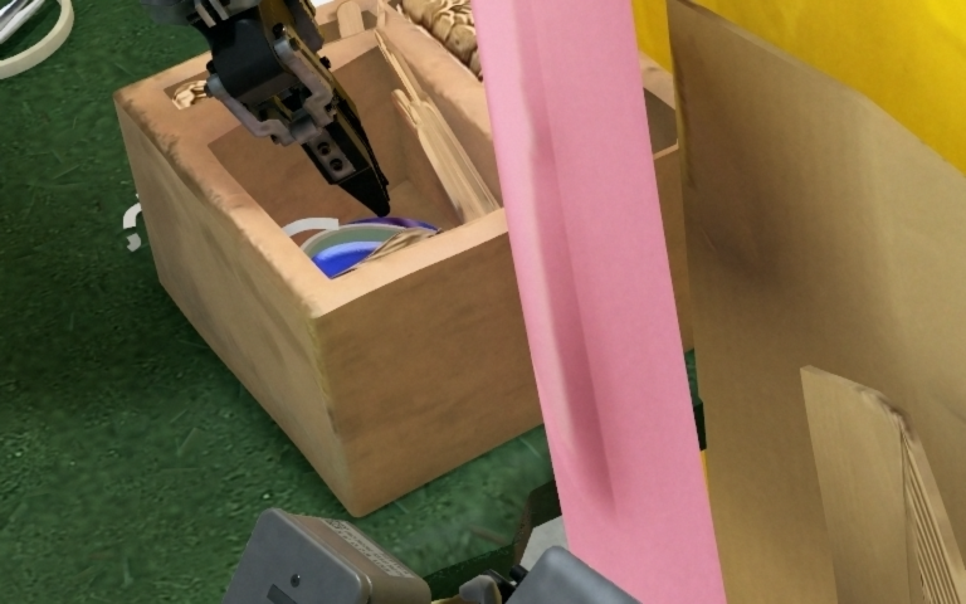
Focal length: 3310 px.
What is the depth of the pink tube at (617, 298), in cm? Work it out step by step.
Physical size ≈ 5.9 cm
Edge pixels: (523, 313), (672, 290)
Size in the image = √((672 − 523)² + (313 − 290)²) = 151 px
Distance from the camera = focal length × physical size ÷ size in the image = 3310 × 5.9 ÷ 151 = 129.3 cm
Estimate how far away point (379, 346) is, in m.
1.318
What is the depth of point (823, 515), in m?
1.359
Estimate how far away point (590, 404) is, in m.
1.293
